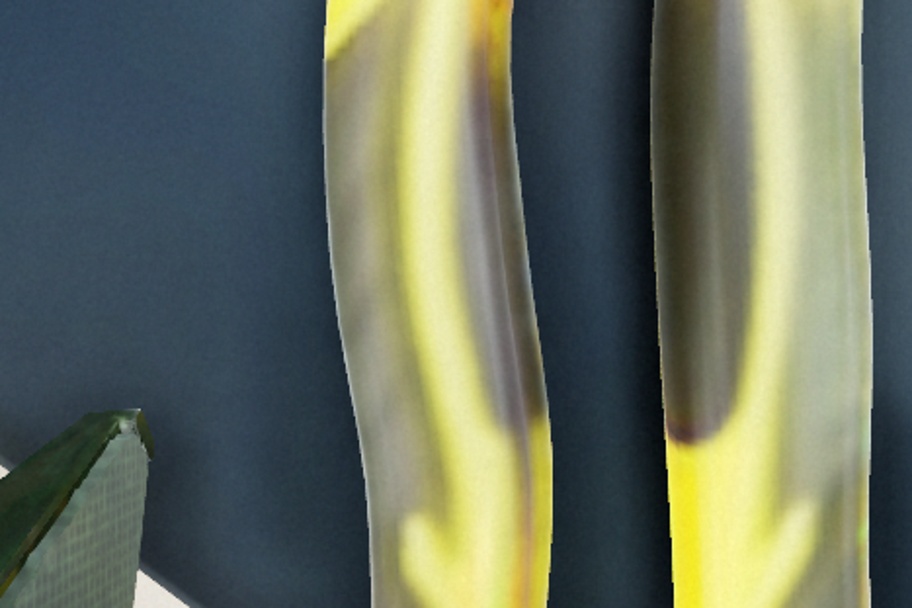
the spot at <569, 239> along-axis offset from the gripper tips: 2.7 centimetres.
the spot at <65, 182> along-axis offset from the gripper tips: 3.1 centimetres.
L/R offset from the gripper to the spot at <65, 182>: 5.4 centimetres left.
